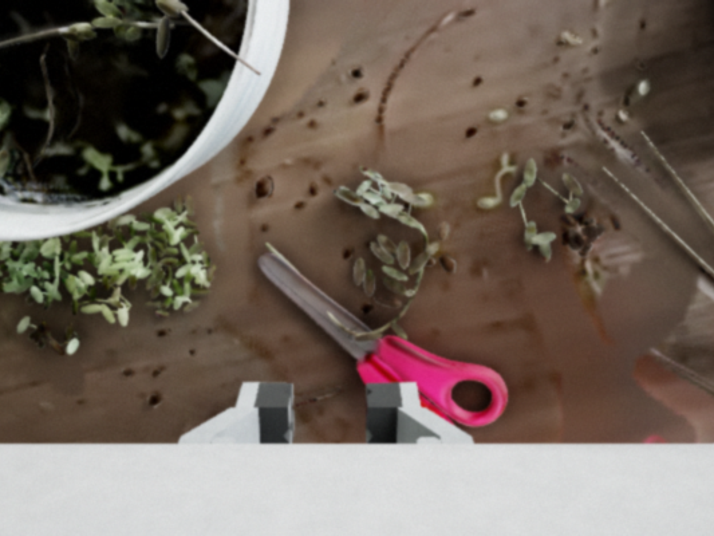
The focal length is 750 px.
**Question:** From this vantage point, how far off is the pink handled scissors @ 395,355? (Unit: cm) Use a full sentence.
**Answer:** The range from the camera to the pink handled scissors @ 395,355 is 34.2 cm.

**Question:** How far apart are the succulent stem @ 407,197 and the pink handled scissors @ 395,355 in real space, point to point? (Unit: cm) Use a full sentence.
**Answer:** distance from the succulent stem @ 407,197 to the pink handled scissors @ 395,355 is roughly 7.6 cm

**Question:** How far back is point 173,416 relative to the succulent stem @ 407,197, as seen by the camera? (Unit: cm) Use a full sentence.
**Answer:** Point 173,416 sits deeper in the scene than the succulent stem @ 407,197, by 5.0 cm.

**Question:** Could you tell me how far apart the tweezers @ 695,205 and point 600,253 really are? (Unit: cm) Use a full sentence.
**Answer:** From the tweezers @ 695,205 to point 600,253 it is 4.4 cm.

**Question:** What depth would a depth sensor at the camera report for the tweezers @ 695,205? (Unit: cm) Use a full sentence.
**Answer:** The tweezers @ 695,205 appears at a camera distance of 32.4 cm.

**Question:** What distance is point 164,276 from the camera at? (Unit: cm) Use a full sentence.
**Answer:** In camera coordinates, point 164,276 has a depth of 33.7 cm.

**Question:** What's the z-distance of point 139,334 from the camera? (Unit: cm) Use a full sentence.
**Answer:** In camera coordinates, point 139,334 has a depth of 34.8 cm.

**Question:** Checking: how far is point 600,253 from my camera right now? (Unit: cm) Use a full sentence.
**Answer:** From the viewpoint of this photo, point 600,253 is 33.7 cm away.

